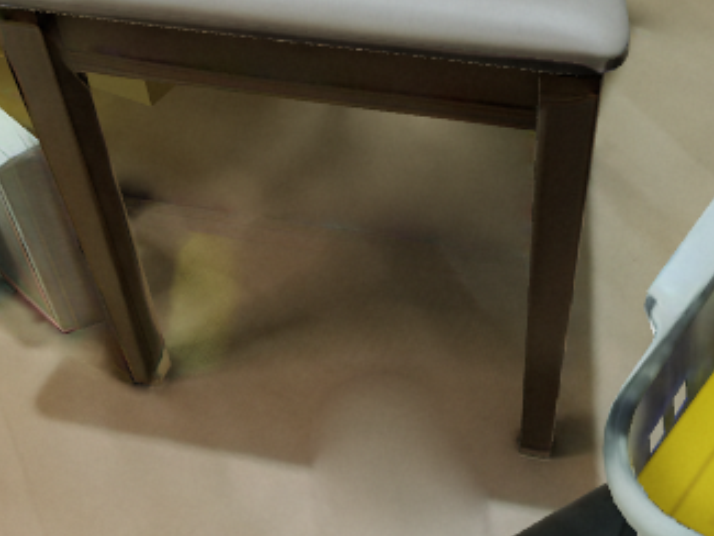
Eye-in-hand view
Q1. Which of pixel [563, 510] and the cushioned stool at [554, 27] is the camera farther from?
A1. the cushioned stool at [554, 27]

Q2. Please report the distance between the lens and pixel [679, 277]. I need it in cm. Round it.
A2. 29 cm

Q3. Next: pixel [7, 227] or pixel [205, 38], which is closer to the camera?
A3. pixel [205, 38]

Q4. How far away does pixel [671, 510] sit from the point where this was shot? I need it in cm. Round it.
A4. 25 cm

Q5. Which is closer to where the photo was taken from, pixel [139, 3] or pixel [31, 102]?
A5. pixel [139, 3]

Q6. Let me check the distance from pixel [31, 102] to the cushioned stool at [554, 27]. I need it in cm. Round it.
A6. 39 cm

